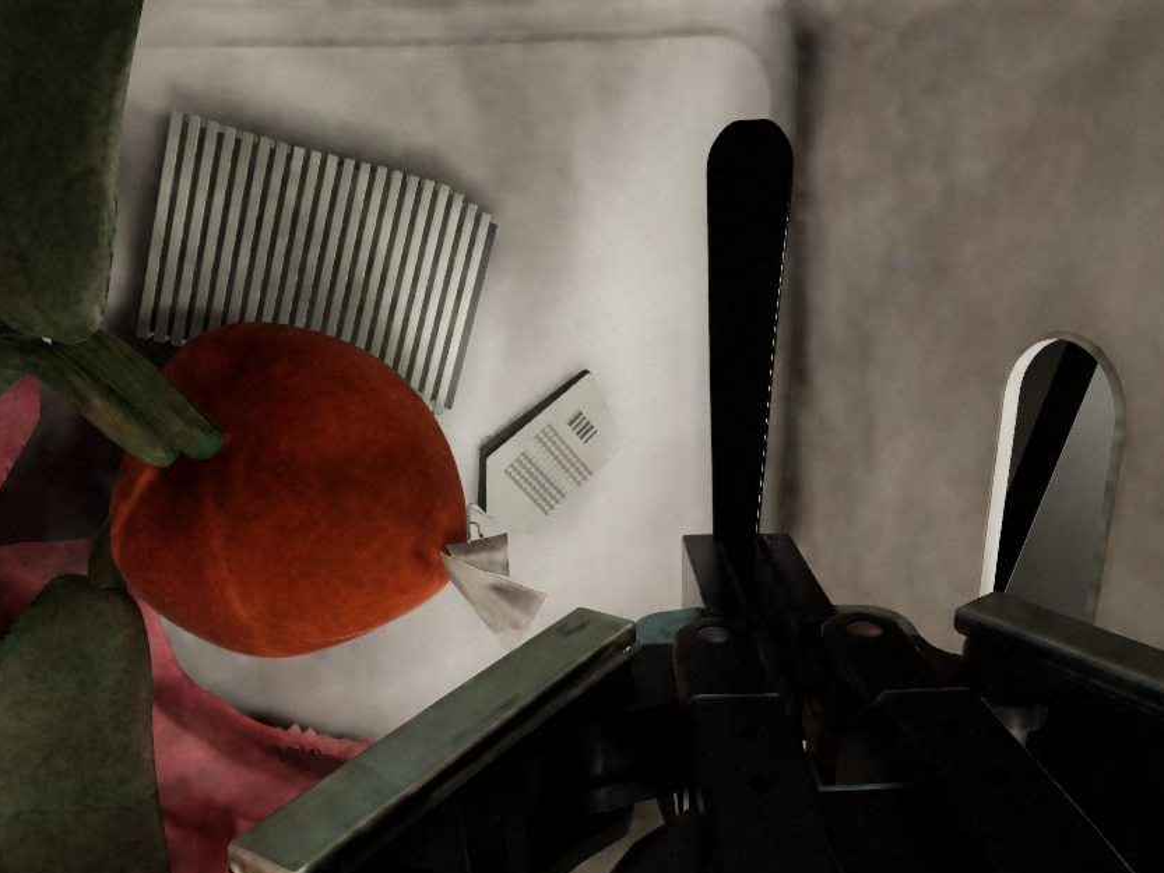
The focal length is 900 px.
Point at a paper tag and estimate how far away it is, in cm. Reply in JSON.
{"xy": [513, 467], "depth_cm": 26.8}
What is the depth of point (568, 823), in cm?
12.5
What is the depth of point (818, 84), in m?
0.255
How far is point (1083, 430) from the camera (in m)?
0.322
